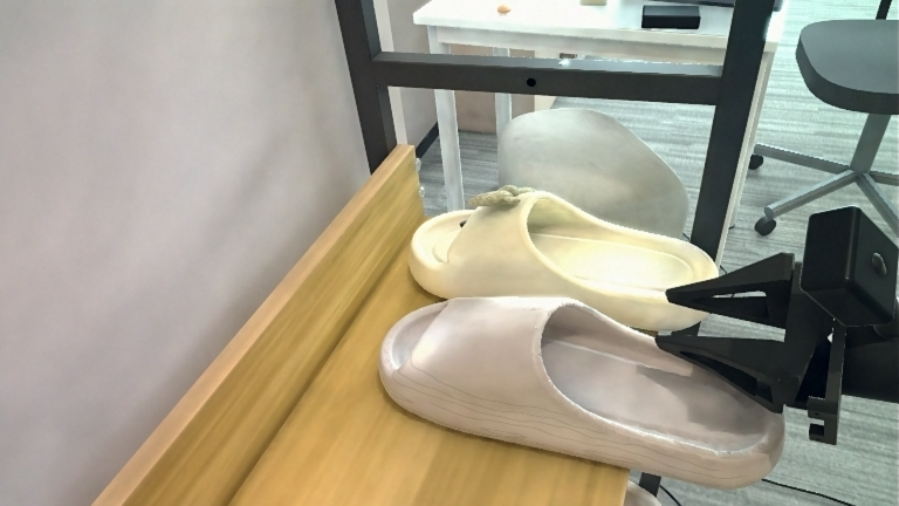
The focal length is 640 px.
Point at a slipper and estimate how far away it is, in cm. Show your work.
Position in the image: (649, 391)
Edges: (386, 335), (785, 426)
Span in pixels = √((785 - 386)² + (426 - 335)²) = 409 px
Real span ≈ 26.7 cm
Depth = focal length · real span / span in pixels = 640 · 26.7 / 409 = 41.8 cm
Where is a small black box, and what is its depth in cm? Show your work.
Position in the image: (663, 14)
Edges: (641, 16), (701, 16)
Span in pixels = 701 - 641 = 60 px
Real span ≈ 11.2 cm
Depth = focal length · real span / span in pixels = 640 · 11.2 / 60 = 119.5 cm
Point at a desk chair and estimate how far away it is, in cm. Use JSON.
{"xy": [864, 75], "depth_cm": 157.9}
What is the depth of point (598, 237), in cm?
54.1
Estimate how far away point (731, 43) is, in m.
0.424
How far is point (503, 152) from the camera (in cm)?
159.0
